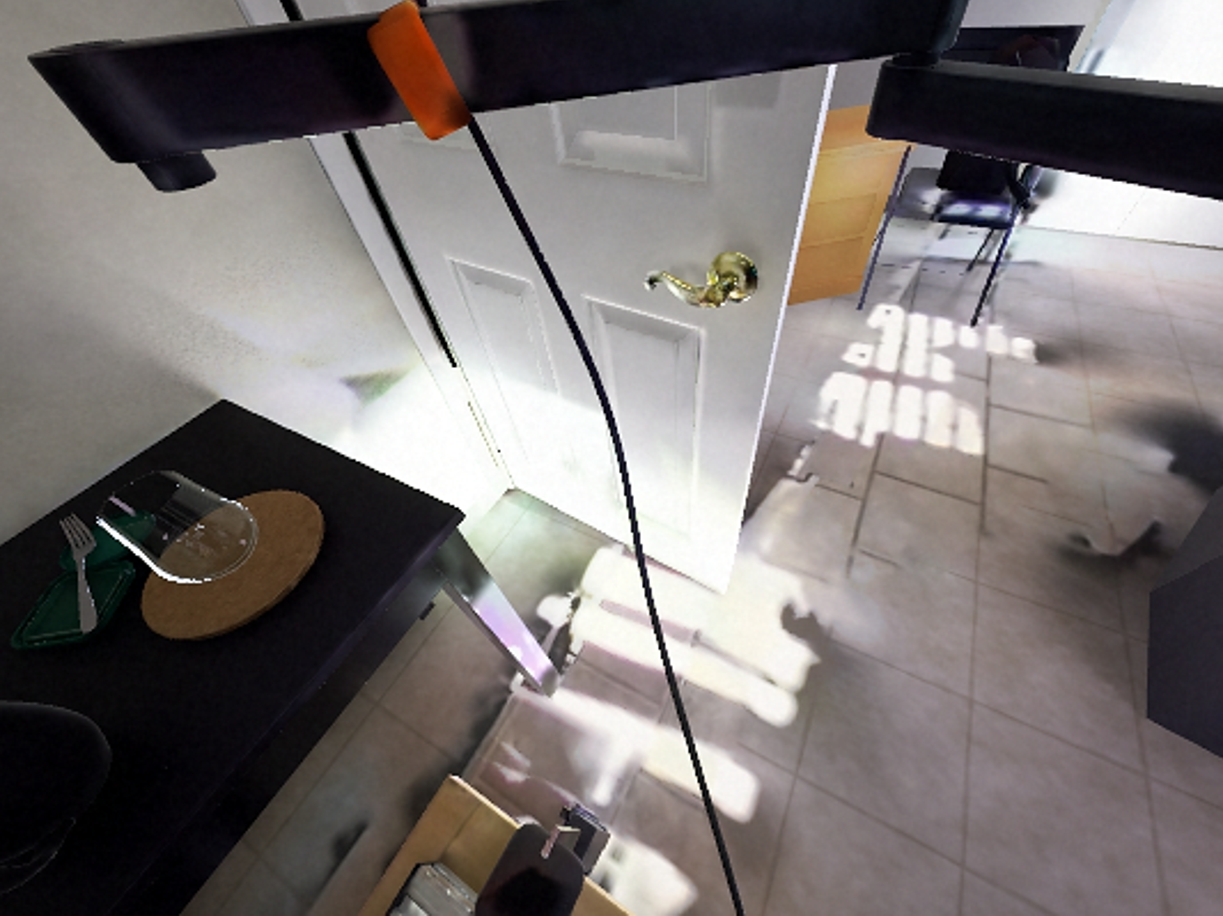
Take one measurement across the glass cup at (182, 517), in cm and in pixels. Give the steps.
Real size: about 9.1 cm
Opposite edges: (156, 571), (199, 484)
Size in pixels = sqrt((199 - 156)^2 + (571 - 484)^2) = 97 px
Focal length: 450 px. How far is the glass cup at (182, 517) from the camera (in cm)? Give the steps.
Distance = focal length * real size / size in pixels = 450 * 9.1 / 97 = 42.2 cm
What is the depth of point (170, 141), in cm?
12.6
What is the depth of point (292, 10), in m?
0.64
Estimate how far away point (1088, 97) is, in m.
0.14
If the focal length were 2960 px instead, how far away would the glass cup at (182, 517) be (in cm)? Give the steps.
Distance = focal length * real size / size in pixels = 2960 * 9.1 / 97 = 277.7 cm
